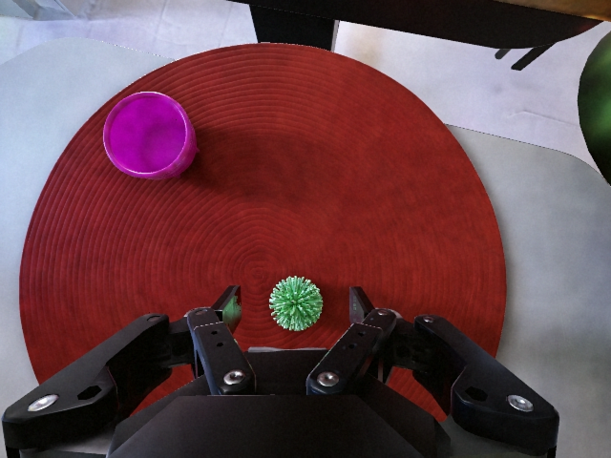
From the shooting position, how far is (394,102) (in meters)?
0.22

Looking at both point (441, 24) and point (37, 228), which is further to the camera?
point (441, 24)

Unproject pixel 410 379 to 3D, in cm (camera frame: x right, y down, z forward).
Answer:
(7.9, 11.3, 21.0)

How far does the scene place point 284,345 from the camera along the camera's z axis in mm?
212

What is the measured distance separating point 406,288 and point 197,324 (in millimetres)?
158

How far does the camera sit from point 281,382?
8.4cm

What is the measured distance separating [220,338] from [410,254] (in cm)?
16.5

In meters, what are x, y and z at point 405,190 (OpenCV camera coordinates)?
(0.078, -0.030, 0.219)

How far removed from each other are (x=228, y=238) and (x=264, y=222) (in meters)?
0.03

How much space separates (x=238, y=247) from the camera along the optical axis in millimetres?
216

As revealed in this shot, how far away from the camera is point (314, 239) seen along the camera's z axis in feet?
0.71

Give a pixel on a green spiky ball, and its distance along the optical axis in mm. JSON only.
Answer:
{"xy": [305, 301], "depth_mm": 192}

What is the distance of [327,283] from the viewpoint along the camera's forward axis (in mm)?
214

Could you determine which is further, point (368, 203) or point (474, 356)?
point (368, 203)

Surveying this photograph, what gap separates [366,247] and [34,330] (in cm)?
26.2

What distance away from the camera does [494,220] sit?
0.22 metres

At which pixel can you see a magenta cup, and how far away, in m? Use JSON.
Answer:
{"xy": [134, 139], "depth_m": 0.210}

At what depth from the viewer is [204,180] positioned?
22.0cm

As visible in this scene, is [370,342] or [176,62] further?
[176,62]
